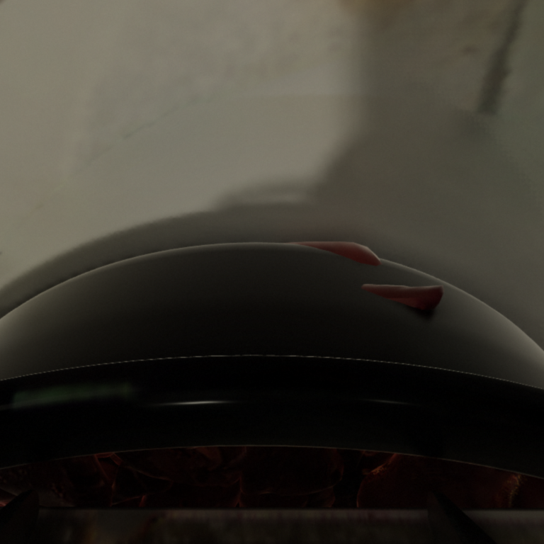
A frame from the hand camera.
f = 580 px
[request] my fingertips and the round black container at (171,342): how far apart (m)? Leave out the unit.
[reply] 0.040
[request] my fingertips and pixel (7,321): how far apart (m)? Leave out the unit.
[reply] 0.120
[request] my fingertips and pixel (401,292): how far apart (m)? Leave out the unit.
[reply] 0.084
